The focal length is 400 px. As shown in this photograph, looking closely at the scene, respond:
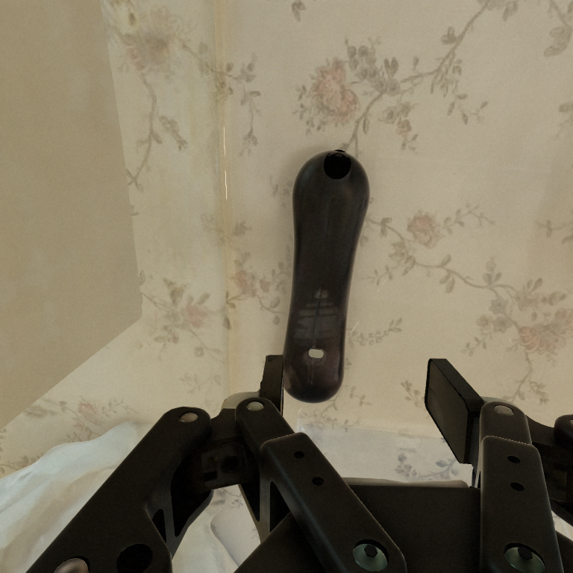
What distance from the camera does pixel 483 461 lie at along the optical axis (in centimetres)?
8.9

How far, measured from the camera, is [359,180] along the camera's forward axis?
0.25 metres

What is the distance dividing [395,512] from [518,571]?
2.4 centimetres

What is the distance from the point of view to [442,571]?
70 mm

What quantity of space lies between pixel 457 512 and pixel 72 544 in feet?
0.24

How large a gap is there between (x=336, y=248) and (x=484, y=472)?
19.2cm

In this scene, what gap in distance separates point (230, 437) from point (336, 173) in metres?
0.18

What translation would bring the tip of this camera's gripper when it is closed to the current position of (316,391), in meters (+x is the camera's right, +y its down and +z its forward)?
(-0.004, 0.045, 0.145)

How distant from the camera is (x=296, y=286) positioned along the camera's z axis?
0.942 ft

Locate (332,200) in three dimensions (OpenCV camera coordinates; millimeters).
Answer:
(29, -54, 253)

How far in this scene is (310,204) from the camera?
0.845 feet

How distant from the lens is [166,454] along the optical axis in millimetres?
95

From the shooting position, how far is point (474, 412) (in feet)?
0.41

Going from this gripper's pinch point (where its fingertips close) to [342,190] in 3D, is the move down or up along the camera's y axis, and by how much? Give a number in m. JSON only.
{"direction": "up", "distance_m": 0.096}

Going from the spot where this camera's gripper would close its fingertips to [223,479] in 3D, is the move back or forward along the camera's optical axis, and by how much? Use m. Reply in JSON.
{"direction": "back", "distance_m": 0.055}

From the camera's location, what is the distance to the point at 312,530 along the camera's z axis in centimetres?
7.1

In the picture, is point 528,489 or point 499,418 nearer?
point 528,489

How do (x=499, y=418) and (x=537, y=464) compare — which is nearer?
(x=537, y=464)

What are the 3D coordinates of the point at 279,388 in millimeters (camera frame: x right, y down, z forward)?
(-2, 33, 132)

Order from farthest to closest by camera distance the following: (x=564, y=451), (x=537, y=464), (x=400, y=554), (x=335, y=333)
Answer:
(x=335, y=333) > (x=564, y=451) > (x=537, y=464) > (x=400, y=554)

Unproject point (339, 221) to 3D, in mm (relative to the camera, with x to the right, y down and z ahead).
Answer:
(34, -42, 259)

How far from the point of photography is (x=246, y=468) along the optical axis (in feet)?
0.38

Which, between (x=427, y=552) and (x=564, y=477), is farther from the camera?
(x=564, y=477)

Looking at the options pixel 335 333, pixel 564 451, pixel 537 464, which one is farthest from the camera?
pixel 335 333

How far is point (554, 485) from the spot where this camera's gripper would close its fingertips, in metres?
0.08
